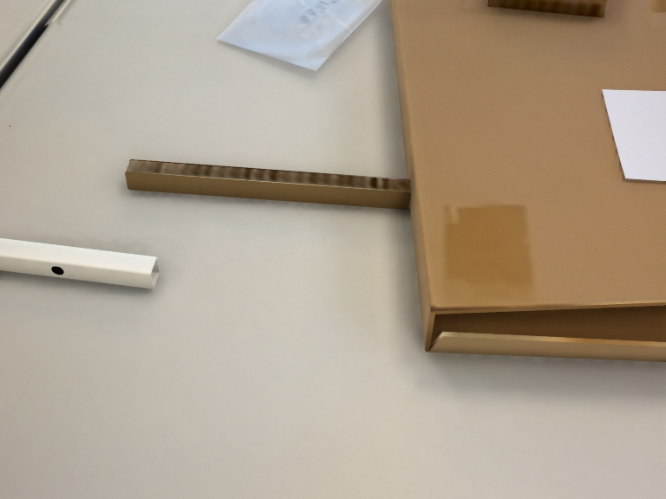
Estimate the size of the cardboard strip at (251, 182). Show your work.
True size ≈ 20.3 cm
Edges: (124, 174), (410, 194)
Size in pixels = √((410 - 124)² + (194 - 174)²) = 287 px
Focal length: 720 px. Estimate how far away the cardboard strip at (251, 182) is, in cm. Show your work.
Distance from the camera = focal length × true size / size in pixels = 720 × 20.3 / 287 = 50.9 cm
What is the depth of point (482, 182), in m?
0.483
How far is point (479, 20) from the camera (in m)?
0.633
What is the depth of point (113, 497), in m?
0.361
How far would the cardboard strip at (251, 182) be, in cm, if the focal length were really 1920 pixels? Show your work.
Distance from the camera = focal length × true size / size in pixels = 1920 × 20.3 / 287 = 135.8 cm
